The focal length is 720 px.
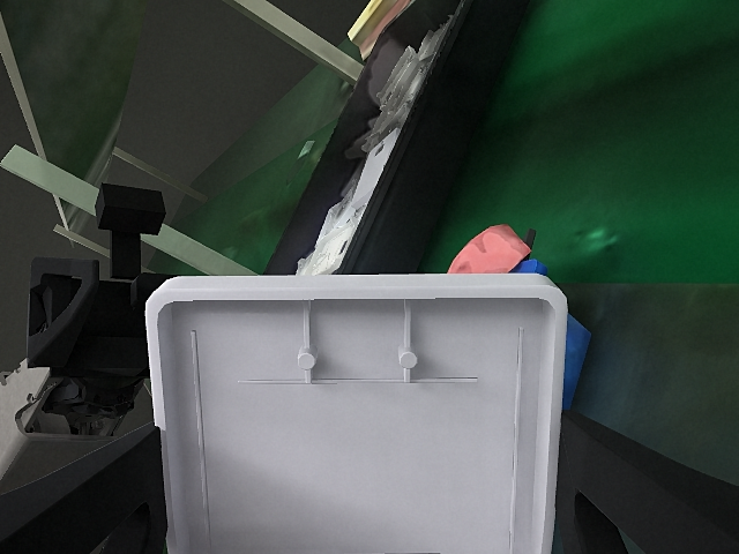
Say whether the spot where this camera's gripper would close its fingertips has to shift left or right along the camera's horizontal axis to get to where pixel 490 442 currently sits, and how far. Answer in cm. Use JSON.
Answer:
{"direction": "right", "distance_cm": 2.3}

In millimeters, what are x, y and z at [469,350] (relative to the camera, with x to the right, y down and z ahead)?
(17, 13, 125)

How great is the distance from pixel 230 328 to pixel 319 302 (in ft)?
0.05

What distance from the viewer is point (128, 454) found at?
104 mm

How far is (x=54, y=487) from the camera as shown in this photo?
88mm

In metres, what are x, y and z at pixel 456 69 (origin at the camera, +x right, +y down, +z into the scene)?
(0.095, -0.225, 0.778)

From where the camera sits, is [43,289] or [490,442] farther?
[43,289]

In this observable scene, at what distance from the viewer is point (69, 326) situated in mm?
398

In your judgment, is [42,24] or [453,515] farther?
[42,24]

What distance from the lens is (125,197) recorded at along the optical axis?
501 millimetres

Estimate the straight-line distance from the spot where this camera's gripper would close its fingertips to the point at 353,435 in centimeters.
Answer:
0.3

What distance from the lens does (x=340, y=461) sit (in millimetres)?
130

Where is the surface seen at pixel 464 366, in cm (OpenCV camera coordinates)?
(1.7, 1.6, 12.5)

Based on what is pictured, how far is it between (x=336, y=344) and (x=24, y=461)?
1.671 ft

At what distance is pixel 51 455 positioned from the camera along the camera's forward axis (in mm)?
561

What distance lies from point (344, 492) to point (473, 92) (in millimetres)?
711

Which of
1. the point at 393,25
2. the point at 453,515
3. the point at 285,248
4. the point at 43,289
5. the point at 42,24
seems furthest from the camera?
the point at 393,25

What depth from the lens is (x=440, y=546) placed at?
134mm

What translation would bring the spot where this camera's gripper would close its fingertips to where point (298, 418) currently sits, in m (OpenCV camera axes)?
(-0.011, -0.005, 0.002)

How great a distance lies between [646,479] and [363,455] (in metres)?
0.06

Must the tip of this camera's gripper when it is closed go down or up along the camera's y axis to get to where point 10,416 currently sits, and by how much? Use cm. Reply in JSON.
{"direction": "down", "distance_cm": 7.6}

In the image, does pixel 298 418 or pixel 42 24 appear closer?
pixel 298 418

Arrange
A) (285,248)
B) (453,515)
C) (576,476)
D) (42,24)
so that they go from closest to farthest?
1. (576,476)
2. (453,515)
3. (42,24)
4. (285,248)

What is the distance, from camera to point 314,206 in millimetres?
1044

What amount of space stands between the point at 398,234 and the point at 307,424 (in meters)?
0.61

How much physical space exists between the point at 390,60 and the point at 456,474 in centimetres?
105.3

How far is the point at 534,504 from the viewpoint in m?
0.13
